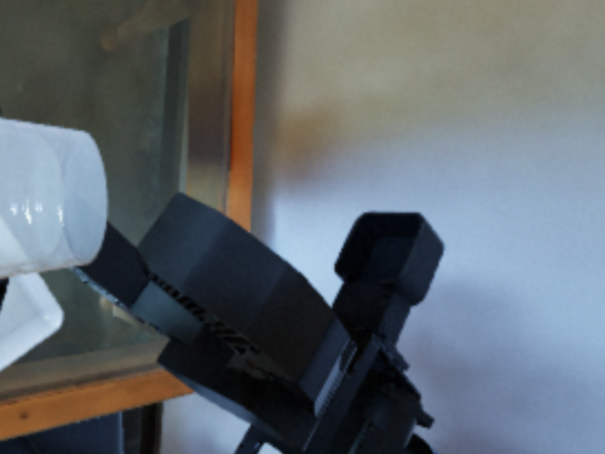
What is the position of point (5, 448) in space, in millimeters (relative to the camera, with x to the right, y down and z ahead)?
(-353, 265, 516)

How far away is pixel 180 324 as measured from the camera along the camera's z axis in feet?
0.771

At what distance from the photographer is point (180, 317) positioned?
237 mm

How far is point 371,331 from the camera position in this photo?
10.78 inches

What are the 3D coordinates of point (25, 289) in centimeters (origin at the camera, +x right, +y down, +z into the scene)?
(-28.8, 6.5, 46.1)

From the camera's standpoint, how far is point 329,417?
9.38 inches

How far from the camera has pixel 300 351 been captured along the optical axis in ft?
0.508

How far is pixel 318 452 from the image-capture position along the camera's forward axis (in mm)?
239

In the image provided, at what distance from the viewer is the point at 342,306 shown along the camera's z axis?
0.963 ft

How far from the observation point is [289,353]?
5.94 inches

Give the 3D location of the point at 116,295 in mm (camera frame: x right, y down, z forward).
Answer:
(-96, 36, 236)

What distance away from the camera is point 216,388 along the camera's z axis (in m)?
0.201
